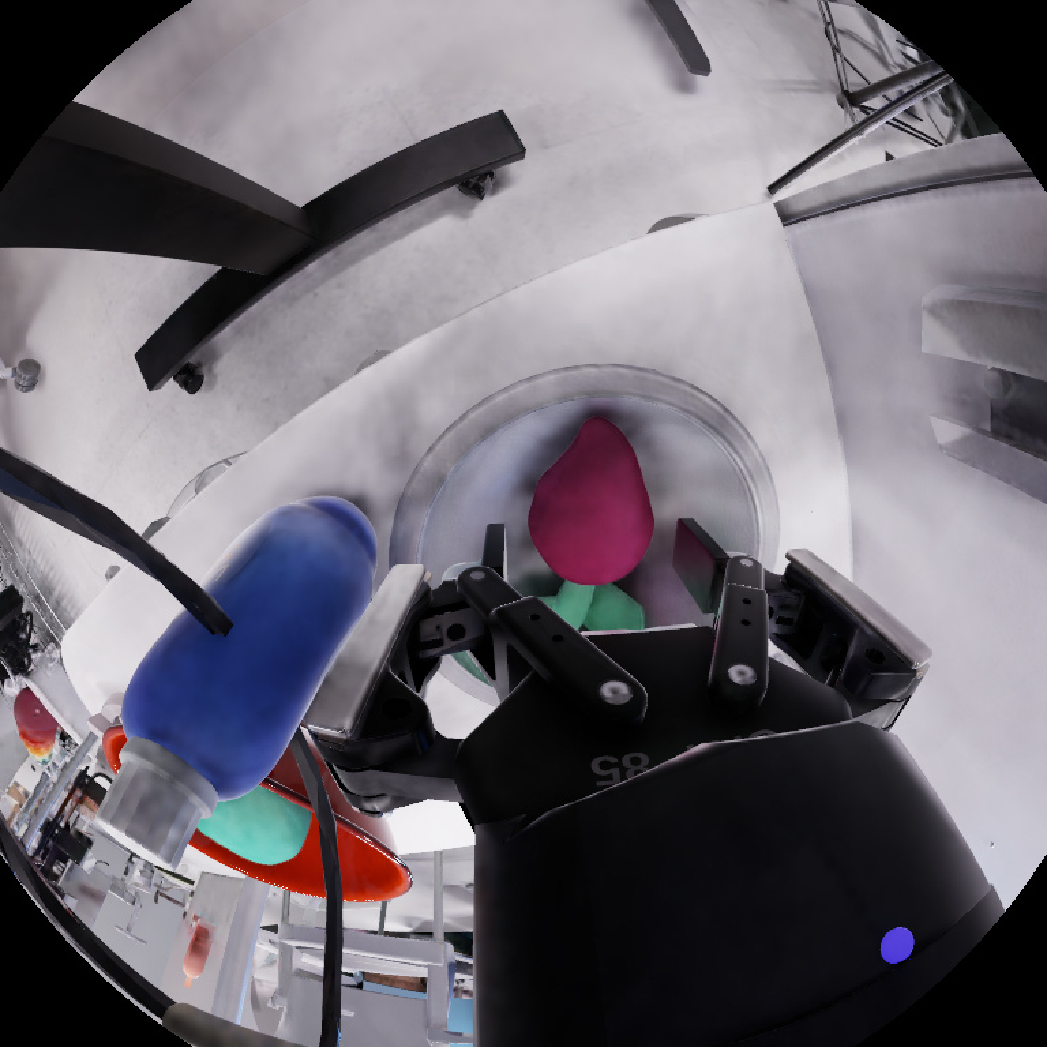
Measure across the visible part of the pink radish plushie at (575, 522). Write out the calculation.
True size ~ 5.4 cm
Edges: (527, 522), (654, 522)
Apparent size = 654 - 527 = 127 px
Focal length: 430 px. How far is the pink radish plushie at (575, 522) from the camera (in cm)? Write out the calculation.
Depth = focal length * true size / apparent size = 430 * 5.4 / 127 = 18.3 cm
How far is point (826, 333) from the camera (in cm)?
12.4
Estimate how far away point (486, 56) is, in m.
0.336
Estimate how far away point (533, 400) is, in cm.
13.5
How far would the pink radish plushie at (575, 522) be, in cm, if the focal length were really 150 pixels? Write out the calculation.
Depth = focal length * true size / apparent size = 150 * 5.4 / 127 = 6.4 cm
